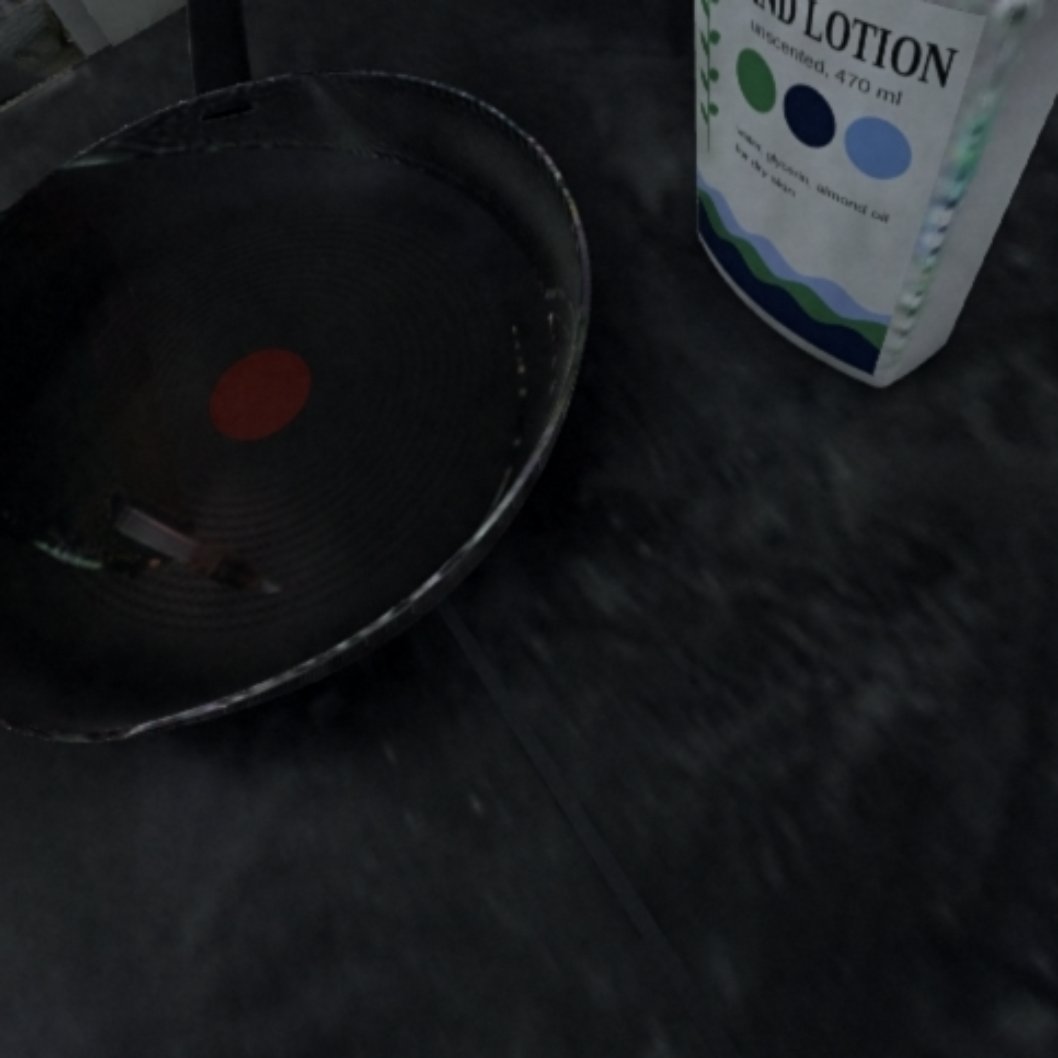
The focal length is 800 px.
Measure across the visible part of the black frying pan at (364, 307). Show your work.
Actual size: about 27.2 cm
Opposite edges: (7, 727), (433, 81)
Size in pixels = sqrt((433 - 7)^2 + (727 - 81)^2) = 774 px
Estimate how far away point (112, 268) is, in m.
0.365
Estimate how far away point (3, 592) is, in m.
0.289
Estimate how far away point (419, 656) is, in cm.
25.3
